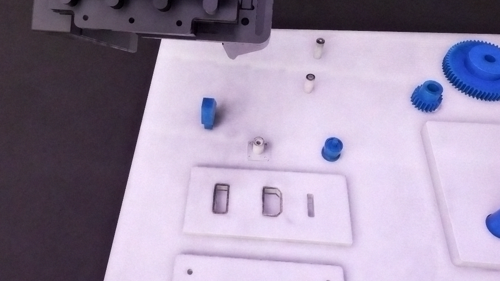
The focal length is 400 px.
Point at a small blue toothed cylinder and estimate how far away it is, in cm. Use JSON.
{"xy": [421, 99], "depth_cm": 33.3}
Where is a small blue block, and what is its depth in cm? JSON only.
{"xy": [207, 117], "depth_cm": 32.5}
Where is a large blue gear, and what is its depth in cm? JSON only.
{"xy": [460, 64], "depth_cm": 35.3}
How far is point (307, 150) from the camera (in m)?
0.322
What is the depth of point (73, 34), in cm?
19.0
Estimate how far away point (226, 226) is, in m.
0.281
